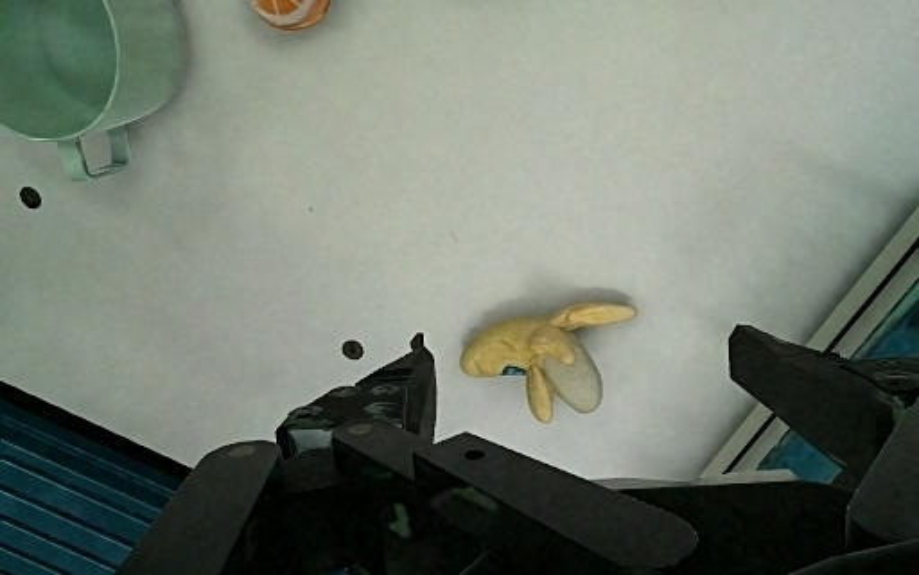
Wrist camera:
Are you pointing at the plush banana at (568,367) closely enough that the miss is under 5cm? True or false? Answer: False
What move in the gripper's own frame would carry the fingertips to pixel (94,54)? I need it in cm. Answer: 32.4cm to the left, 14.8cm up and 27.0cm forward
Give the vertical distance between the gripper's pointing direction and pixel (519,415) in the hand-mounted camera view. I need it in cm. Answer: 14.5cm down
